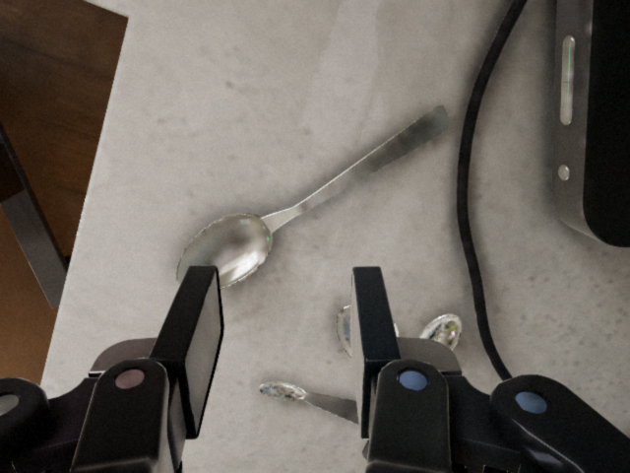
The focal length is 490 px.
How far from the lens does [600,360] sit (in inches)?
12.77

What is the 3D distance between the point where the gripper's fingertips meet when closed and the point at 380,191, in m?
0.149

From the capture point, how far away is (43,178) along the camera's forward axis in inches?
43.69

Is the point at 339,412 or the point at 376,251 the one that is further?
the point at 339,412

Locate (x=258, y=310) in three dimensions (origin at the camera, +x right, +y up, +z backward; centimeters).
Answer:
(-3.2, -4.2, -27.9)

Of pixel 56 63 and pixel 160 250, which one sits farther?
pixel 56 63

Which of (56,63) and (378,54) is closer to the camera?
(378,54)

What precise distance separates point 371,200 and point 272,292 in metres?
0.076

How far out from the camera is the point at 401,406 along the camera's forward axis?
77mm

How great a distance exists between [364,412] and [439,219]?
0.195m

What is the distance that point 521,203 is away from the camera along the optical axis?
280 mm

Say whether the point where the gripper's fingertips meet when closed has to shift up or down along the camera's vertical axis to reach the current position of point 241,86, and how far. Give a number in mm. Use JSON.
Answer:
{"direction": "up", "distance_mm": 89}

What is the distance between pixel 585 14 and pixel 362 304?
19.5 centimetres

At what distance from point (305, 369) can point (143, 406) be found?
0.226m

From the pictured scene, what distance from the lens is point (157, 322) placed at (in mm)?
273

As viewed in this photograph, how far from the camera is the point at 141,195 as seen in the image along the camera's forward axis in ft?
0.818

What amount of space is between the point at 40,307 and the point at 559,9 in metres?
1.287

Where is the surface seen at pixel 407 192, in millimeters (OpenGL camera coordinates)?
(51, 24, -268)

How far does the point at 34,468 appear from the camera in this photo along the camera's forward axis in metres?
0.077

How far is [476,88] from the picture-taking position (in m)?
0.248

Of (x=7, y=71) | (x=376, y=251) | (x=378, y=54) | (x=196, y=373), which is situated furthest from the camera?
(x=7, y=71)

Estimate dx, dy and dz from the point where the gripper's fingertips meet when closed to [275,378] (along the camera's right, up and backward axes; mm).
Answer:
(-17, -70, -166)

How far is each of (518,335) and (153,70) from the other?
261 millimetres

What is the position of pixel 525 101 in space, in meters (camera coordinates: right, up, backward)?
(0.112, 0.072, -0.261)

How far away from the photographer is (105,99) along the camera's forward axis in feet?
3.522

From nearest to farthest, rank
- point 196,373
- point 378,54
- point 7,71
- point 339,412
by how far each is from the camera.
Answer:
point 196,373, point 378,54, point 339,412, point 7,71

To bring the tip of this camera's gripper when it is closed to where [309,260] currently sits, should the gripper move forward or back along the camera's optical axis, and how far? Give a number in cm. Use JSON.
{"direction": "forward", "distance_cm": 14.4}
